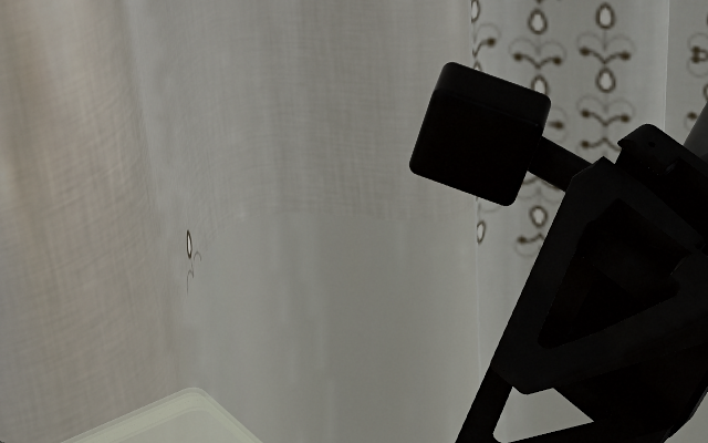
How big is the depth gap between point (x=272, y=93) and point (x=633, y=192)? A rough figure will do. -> 0.32 m
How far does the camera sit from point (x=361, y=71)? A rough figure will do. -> 0.80 m
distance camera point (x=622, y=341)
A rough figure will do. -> 0.46 m
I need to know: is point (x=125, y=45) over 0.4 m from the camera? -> yes
